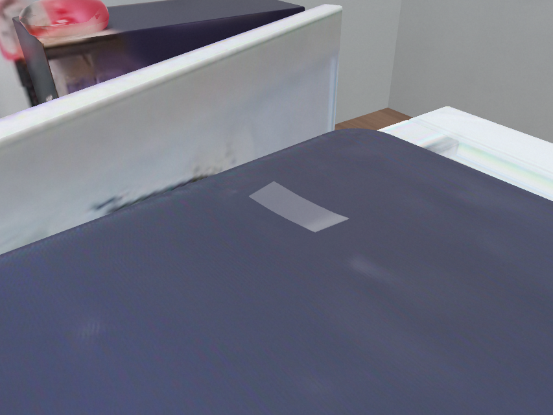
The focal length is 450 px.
How far from point (268, 288) is point (517, 314)?
a) 2.5 in
b) 4.5 in
a
What's the distance to point (430, 177) from the camera position?
a) 6.6 in
b) 10.3 in
a
Which is further into the scene, point (276, 233) or point (35, 299)?
a) point (35, 299)
b) point (276, 233)
b
Would point (517, 314) be more than 2 in from the camera in this shot?
a) No
b) Yes
b
Which is more close to camera, point (268, 288) or point (235, 10)?
a) point (268, 288)
b) point (235, 10)
a
Work out how far point (424, 349) is from the camera's viewpoint.
a) 6.2 in
b) 4.0 in
b
how far apart point (430, 177) and point (35, 299)
a) 2.8 in
b) 5.2 in
b
